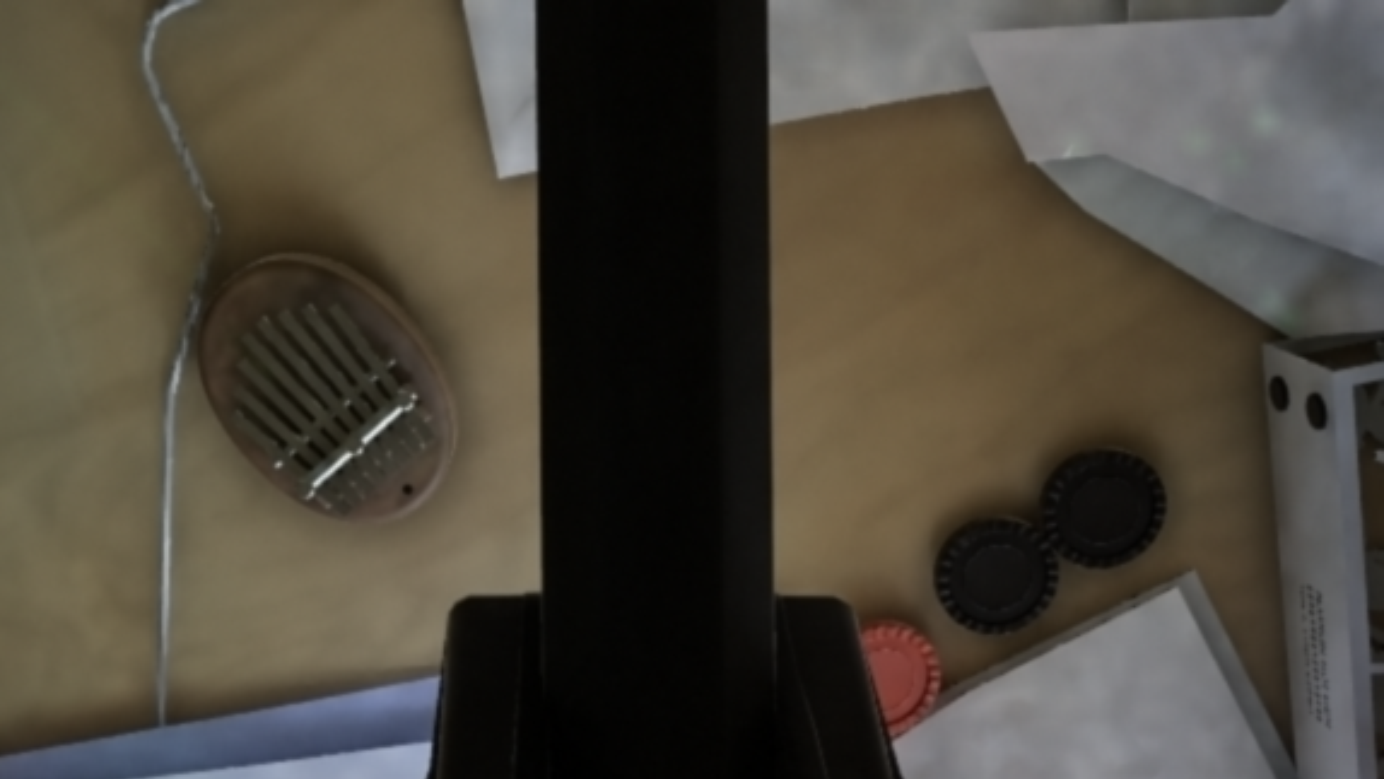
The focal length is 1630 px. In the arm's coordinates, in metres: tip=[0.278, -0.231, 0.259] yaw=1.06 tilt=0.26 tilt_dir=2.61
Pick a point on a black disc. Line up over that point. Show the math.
Black disc: pixel (1095, 517)
Where the gripper would land: (617, 242)
Error right in the picture ≈ 0.124 m
Error up in the picture ≈ -0.070 m
Picture right, in the arm's axes = (cos(yaw), sin(yaw)) = (cos(1.06), sin(1.06)) = (0.489, 0.872)
Picture up, in the arm's axes = (-sin(yaw), cos(yaw)) = (-0.872, 0.489)
Move = error right · picture right + error up · picture up = 0.124 · (0.489, 0.872) + (-0.070) · (-0.872, 0.489) = (0.122, 0.074) m
Target = tip + move = (0.278, -0.231) + (0.122, 0.074) = (0.400, -0.157) m
Length of the move = √(0.122² + 0.074²) = 0.143 m
Lined up before the move (within 0.02 m)? 0.143 ≥ 0.02, so no
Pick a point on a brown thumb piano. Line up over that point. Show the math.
Brown thumb piano: pixel (338, 358)
Where the gripper would land: (617, 242)
Error right in the picture ≈ -0.067 m
Error up in the picture ≈ -0.025 m
Picture right, in the arm's axes = (cos(yaw), sin(yaw)) = (cos(1.06), sin(1.06)) = (0.489, 0.872)
Picture up, in the arm's axes = (-sin(yaw), cos(yaw)) = (-0.872, 0.489)
Move = error right · picture right + error up · picture up = -0.067 · (0.489, 0.872) + (-0.025) · (-0.872, 0.489) = (-0.011, -0.071) m
Target = tip + move = (0.278, -0.231) + (-0.011, -0.071) = (0.267, -0.302) m
Length of the move = √((-0.011)² + (-0.071)²) = 0.072 m
Lined up before the move (within 0.02 m)? 0.072 ≥ 0.02, so no
